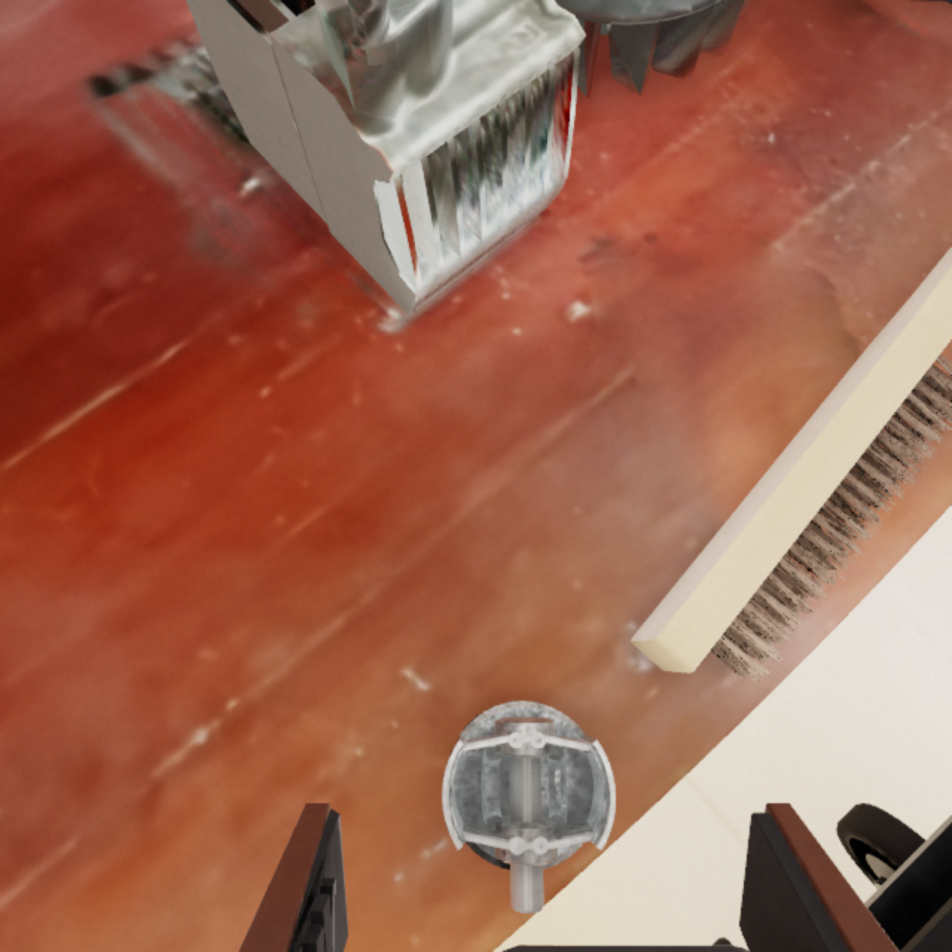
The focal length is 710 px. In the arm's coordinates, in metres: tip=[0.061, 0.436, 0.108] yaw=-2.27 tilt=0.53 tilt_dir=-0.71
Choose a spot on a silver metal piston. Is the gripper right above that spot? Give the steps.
Silver metal piston: at (521, 787)
Going straight down, the gripper lands at: (517, 795)
Offset right in the picture ≈ 0.002 m
Offset up in the picture ≈ 0.002 m
Picture right, in the arm's axes = (cos(yaw), sin(yaw)) = (cos(-2.27), sin(-2.27)) = (-0.644, -0.765)
Picture up, in the arm's axes = (-sin(yaw), cos(yaw)) = (0.765, -0.644)
Move = offset right × picture right + offset up × picture up = 0.002 × (-0.644, -0.765) + 0.002 × (0.765, -0.644) = (0.000, -0.003) m
Target = tip + move = (0.061, 0.436) + (0.000, -0.003) = (0.061, 0.433) m
Distance to move = √(0.000² + (-0.003)²) = 0.003 m
Lined up (within 0.02 m)? 0.003 < 0.02, so yes
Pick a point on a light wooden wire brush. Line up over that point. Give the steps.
Light wooden wire brush: at (747, 557)
Going straight down, the gripper lands at: (517, 795)
Offset right in the picture ≈ 0.076 m
Offset up in the picture ≈ 0.072 m
Picture right, in the arm's axes = (cos(yaw), sin(yaw)) = (cos(-2.27), sin(-2.27)) = (-0.644, -0.765)
Picture up, in the arm's axes = (-sin(yaw), cos(yaw)) = (0.765, -0.644)
Move = offset right × picture right + offset up × picture up = 0.076 × (-0.644, -0.765) + 0.072 × (0.765, -0.644) = (0.006, -0.105) m
Target = tip + move = (0.061, 0.436) + (0.006, -0.105) = (0.067, 0.331) m
Distance to move = √(0.006² + (-0.105)²) = 0.105 m
Lined up to begin with (within 0.02 m)? 0.105 ≥ 0.02, so no
